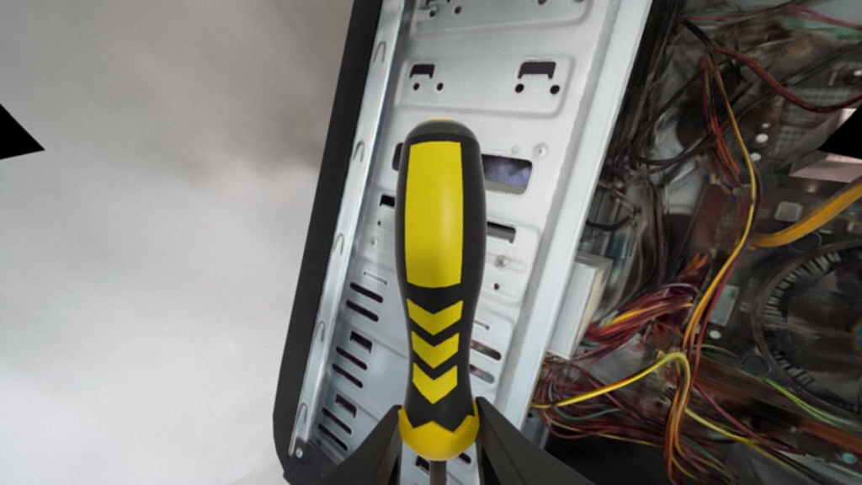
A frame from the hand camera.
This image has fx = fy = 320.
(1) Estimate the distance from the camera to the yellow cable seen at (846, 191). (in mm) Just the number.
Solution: 151
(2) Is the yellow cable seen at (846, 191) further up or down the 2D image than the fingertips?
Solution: up
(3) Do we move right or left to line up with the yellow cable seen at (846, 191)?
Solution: right
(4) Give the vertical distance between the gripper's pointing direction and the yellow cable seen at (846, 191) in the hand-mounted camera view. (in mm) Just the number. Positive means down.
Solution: -73
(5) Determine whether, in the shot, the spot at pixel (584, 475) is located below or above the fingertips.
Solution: below
